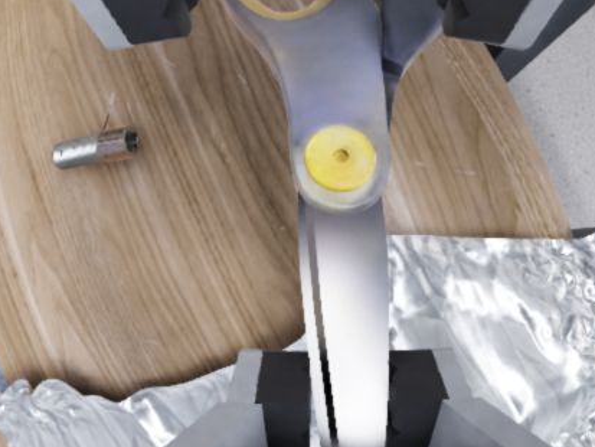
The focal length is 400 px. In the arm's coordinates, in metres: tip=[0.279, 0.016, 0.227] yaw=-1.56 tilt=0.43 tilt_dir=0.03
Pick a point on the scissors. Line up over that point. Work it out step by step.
Scissors: at (373, 41)
Going straight down, the gripper lands at: (329, 298)
Offset right in the image ≈ 0.007 m
Offset up in the image ≈ 0.074 m
Image right, in the arm's axes = (cos(yaw), sin(yaw)) = (cos(-1.56), sin(-1.56)) = (0.011, -1.000)
Image up, in the arm's axes = (-sin(yaw), cos(yaw)) = (1.000, 0.011)
Move = offset right × image right + offset up × image up = 0.007 × (0.011, -1.000) + 0.074 × (1.000, 0.011) = (0.074, -0.006) m
Goal = tip + move = (0.279, 0.016) + (0.074, -0.006) = (0.353, 0.010) m
Length of the move = √(0.074² + (-0.006)²) = 0.074 m
Already lined up (within 0.02 m)? 0.074 ≥ 0.02, so no
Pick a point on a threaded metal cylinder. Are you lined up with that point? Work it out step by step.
Threaded metal cylinder: at (105, 146)
Going straight down, the gripper lands at: (329, 298)
Offset right in the image ≈ -0.147 m
Offset up in the image ≈ 0.098 m
Image right, in the arm's axes = (cos(yaw), sin(yaw)) = (cos(-1.56), sin(-1.56)) = (0.011, -1.000)
Image up, in the arm's axes = (-sin(yaw), cos(yaw)) = (1.000, 0.011)
Move = offset right × image right + offset up × image up = -0.147 × (0.011, -1.000) + 0.098 × (1.000, 0.011) = (0.096, 0.148) m
Goal = tip + move = (0.279, 0.016) + (0.096, 0.148) = (0.375, 0.164) m
Length of the move = √(0.096² + 0.148²) = 0.176 m
Lined up (within 0.02 m)? 0.176 ≥ 0.02, so no
